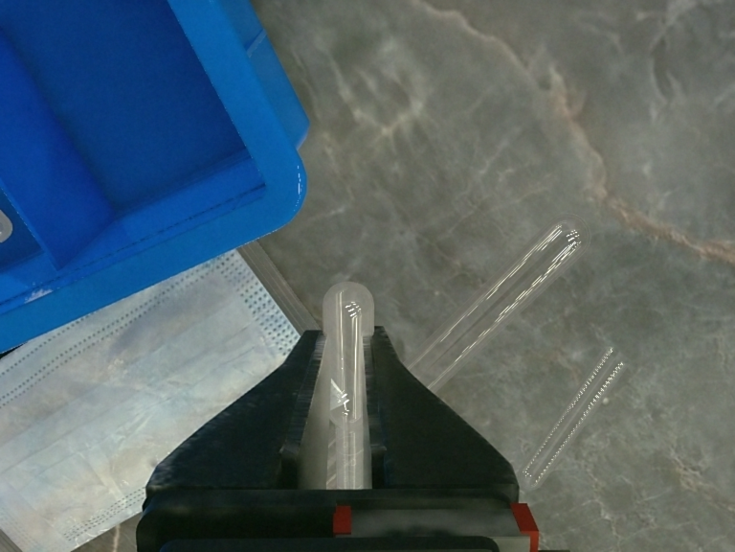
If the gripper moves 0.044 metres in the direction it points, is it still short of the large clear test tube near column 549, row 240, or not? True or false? true
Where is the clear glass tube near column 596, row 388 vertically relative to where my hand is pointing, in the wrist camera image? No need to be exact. down by 0.05 metres
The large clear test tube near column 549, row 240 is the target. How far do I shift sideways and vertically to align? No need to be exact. right by 0.07 metres / up by 0.01 metres
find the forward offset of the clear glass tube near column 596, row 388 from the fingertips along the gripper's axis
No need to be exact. 0.12 metres
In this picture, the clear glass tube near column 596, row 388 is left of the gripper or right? right
